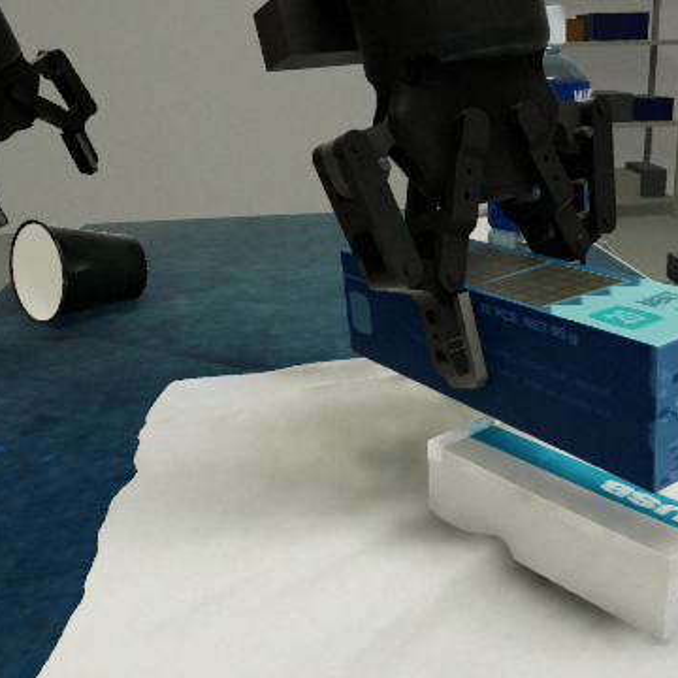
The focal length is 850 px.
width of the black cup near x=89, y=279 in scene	0.072 m.
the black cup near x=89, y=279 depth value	0.734 m.
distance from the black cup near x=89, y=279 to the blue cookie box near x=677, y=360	0.607 m.
